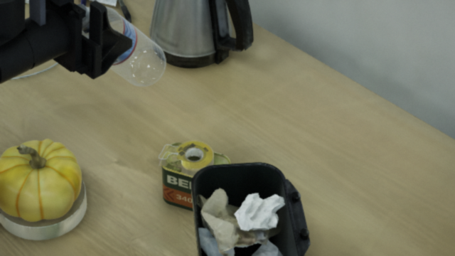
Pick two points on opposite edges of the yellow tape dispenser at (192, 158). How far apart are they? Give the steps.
Real size ≈ 8.0 cm
Endpoints: (158, 158), (213, 158)
Size in pixels = 213 - 158 = 55 px
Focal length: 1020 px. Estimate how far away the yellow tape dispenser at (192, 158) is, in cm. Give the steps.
Distance from the camera = focal length * real size / size in pixels = 1020 * 8.0 / 55 = 148.4 cm
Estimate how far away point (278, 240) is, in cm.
141.7
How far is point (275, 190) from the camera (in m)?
1.400
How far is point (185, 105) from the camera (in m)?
1.698
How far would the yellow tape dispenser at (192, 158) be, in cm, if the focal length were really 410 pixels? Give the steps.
Distance from the camera = focal length * real size / size in pixels = 410 * 8.0 / 55 = 59.6 cm
